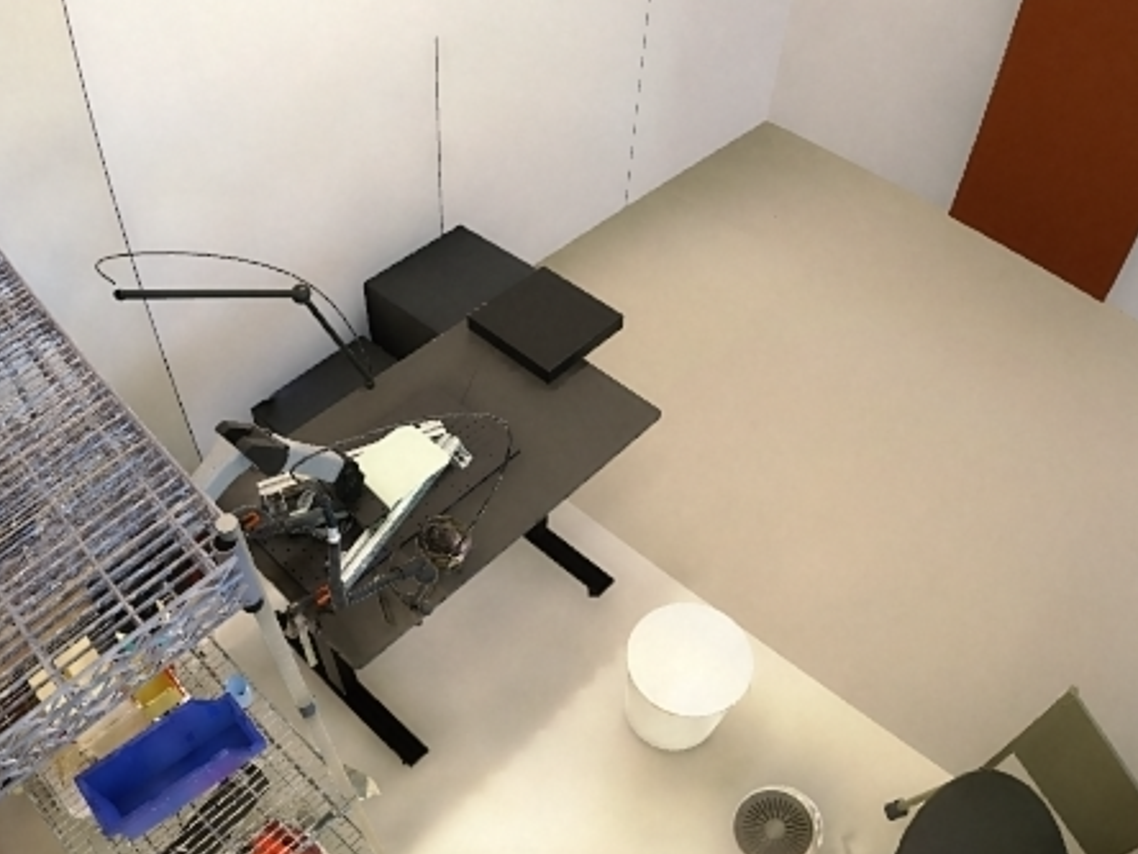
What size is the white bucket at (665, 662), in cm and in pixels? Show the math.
Real span ≈ 31.7 cm
Edges: (628, 675), (750, 675)
Apparent span = 750 − 628 = 122 px
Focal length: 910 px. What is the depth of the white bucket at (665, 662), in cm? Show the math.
Depth = focal length × real span / apparent span = 910 × 31.7 / 122 = 236.5 cm
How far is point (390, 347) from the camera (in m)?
3.158
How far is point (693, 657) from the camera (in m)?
2.270
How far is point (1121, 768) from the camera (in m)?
1.448
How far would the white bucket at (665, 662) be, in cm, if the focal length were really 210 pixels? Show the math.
Depth = focal length × real span / apparent span = 210 × 31.7 / 122 = 54.6 cm
